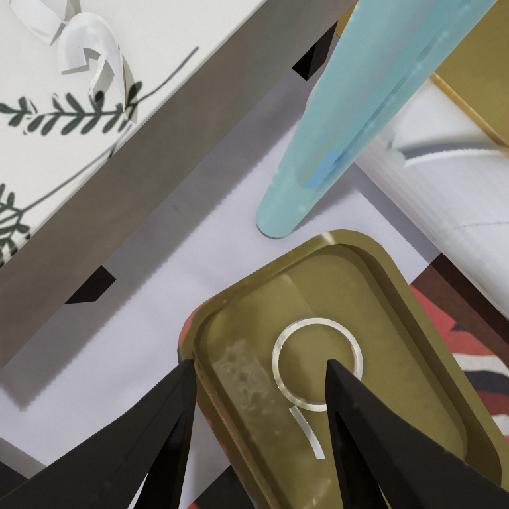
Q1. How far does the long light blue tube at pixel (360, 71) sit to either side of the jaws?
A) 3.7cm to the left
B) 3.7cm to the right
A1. B

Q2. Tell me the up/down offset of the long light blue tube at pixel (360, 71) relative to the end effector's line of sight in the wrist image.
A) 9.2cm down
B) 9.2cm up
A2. B

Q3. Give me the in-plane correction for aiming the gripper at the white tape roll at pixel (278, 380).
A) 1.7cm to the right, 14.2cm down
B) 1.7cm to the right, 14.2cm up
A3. A

